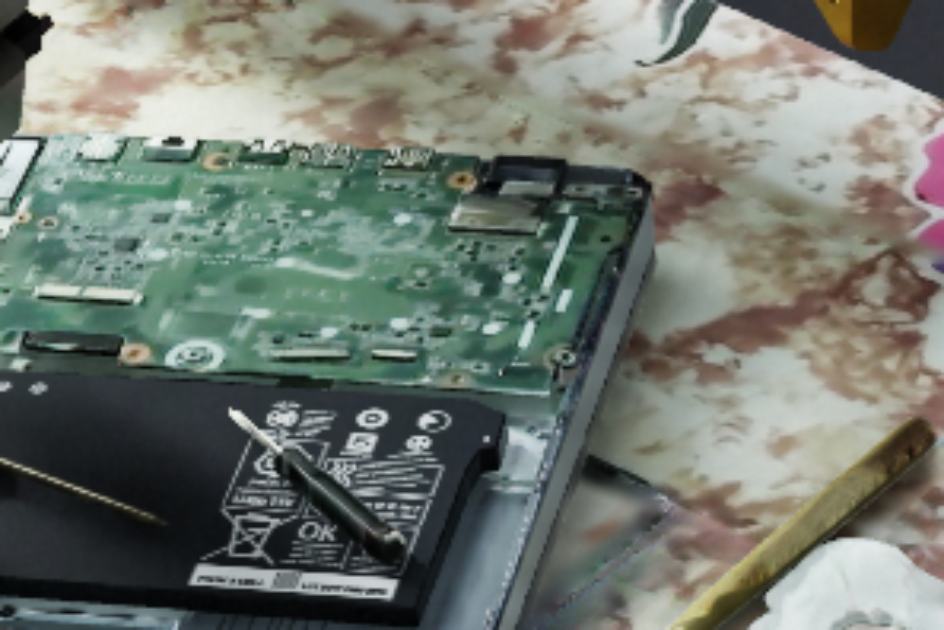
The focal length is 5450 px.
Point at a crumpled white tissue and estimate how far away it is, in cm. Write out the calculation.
Pixel: (847, 571)
Opposite edges: (750, 625), (934, 579)
Span in the image = √((934 - 750)² + (625 - 579)²) = 190 px
True span ≈ 5.0 cm
Depth = focal length × true span / span in the image = 5450 × 5.0 / 190 = 143.4 cm
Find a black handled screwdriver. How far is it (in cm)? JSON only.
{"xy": [357, 510], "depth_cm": 140.2}
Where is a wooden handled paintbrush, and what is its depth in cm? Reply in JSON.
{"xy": [729, 590], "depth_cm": 141.7}
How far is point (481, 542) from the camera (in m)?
1.420
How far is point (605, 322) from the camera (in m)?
1.484
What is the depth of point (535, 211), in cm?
151.6
